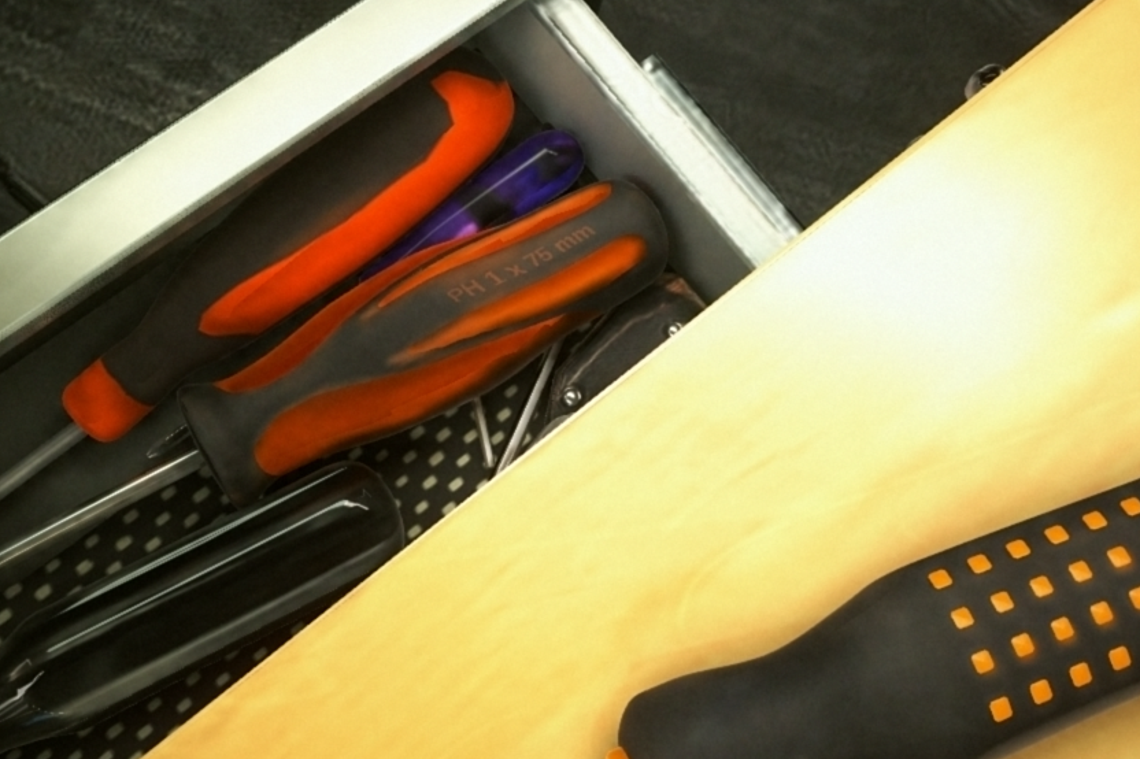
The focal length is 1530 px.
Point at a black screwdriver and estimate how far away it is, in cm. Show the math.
Pixel: (213, 588)
Edges: (121, 568), (179, 679)
Size in the image = √((179 - 121)² + (679 - 568)²) = 125 px
True size ≈ 2.6 cm
Distance from the camera = focal length × true size / size in the image = 1530 × 2.6 / 125 = 31.8 cm
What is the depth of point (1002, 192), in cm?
25.2
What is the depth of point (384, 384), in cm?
31.6
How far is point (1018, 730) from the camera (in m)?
0.203
